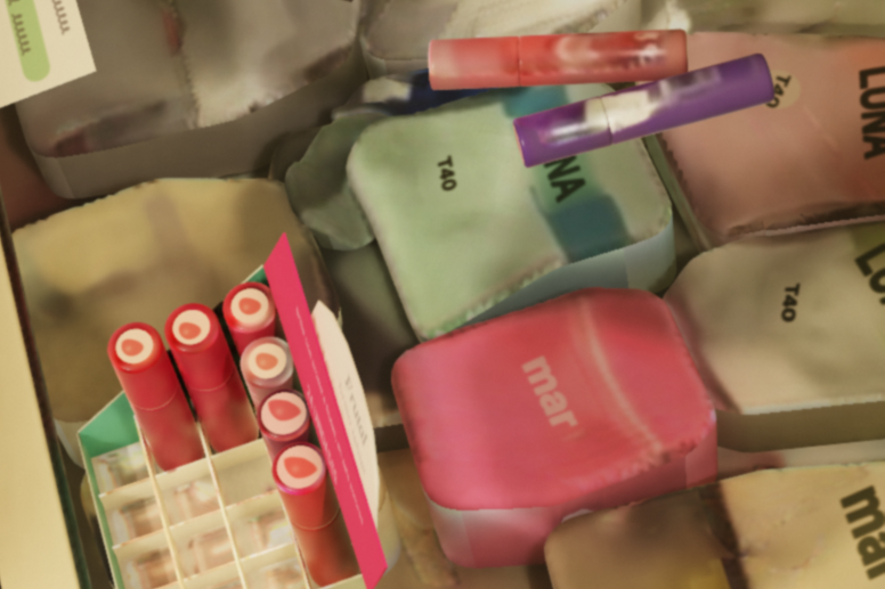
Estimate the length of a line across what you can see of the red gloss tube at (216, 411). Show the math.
Physical span ~ 1.7 cm
Edge pixels: (199, 418), (248, 399)
Span in the image = sqrt((248 - 199)**2 + (418 - 399)**2) = 53 px
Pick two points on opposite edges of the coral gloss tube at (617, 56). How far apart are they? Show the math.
Physical span ~ 5.6 cm
Edge pixels: (518, 61), (687, 53)
Span in the image = sqrt((687 - 518)**2 + (61 - 53)**2) = 169 px
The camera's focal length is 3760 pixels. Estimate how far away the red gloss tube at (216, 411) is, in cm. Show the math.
Distance from the camera = focal length * physical span / span in the image = 3760 * 1.7 / 53 = 120.6 cm
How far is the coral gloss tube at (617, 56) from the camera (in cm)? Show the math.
Distance from the camera = focal length * physical span / span in the image = 3760 * 5.6 / 169 = 124.6 cm
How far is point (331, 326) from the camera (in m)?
1.11
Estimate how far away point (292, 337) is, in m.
1.13
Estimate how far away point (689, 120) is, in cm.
124.4
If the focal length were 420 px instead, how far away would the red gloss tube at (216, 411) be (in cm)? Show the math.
Distance from the camera = focal length * physical span / span in the image = 420 * 1.7 / 53 = 13.5 cm
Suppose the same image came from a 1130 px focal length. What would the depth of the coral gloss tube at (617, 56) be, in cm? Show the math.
Distance from the camera = focal length * physical span / span in the image = 1130 * 5.6 / 169 = 37.4 cm
